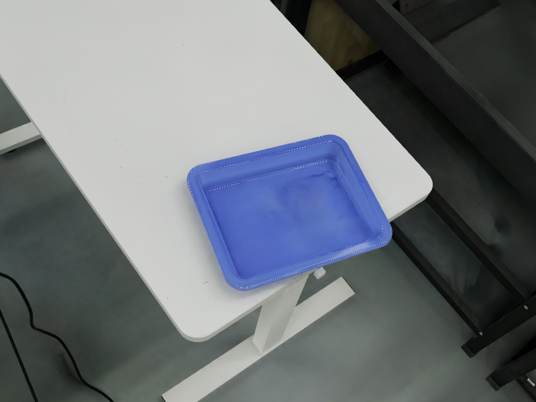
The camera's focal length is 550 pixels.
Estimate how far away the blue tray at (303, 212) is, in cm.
105.1
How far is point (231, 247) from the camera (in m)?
0.980
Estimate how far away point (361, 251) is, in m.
0.982
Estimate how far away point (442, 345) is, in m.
1.816
